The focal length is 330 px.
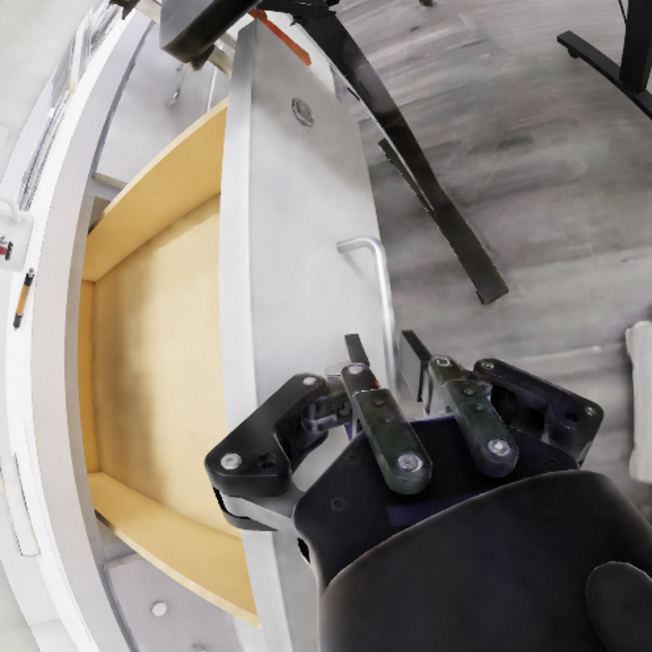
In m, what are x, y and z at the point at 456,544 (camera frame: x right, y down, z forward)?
(0.018, 0.030, 0.036)

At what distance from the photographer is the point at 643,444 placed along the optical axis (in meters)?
0.46

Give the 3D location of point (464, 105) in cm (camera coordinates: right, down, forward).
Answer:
(46.1, -73.0, 85.6)

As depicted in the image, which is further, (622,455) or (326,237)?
(622,455)

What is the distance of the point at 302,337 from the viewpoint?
154 millimetres

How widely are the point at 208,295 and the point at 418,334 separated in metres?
0.70

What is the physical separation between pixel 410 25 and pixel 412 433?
1.63m

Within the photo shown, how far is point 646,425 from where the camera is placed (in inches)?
18.03

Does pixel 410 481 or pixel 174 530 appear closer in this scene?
pixel 410 481

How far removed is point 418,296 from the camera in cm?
91.2

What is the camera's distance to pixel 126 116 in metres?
0.33

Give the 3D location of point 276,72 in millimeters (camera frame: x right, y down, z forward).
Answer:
(-32, -167, 171)

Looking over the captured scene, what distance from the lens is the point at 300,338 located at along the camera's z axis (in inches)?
5.99

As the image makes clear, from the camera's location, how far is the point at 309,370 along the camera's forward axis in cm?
15.4

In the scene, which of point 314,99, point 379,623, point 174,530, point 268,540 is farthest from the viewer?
point 174,530

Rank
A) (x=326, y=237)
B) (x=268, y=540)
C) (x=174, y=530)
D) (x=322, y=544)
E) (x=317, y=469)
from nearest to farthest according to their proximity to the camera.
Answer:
1. (x=322, y=544)
2. (x=268, y=540)
3. (x=317, y=469)
4. (x=326, y=237)
5. (x=174, y=530)

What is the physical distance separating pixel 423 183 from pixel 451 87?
2.007ft

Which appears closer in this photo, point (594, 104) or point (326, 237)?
point (326, 237)

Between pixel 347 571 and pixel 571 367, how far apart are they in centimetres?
88.1

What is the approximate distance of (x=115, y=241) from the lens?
1.273 feet

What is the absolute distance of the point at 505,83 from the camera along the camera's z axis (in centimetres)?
77.7

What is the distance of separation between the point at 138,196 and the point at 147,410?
10.21 inches

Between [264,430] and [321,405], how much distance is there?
0.100 feet
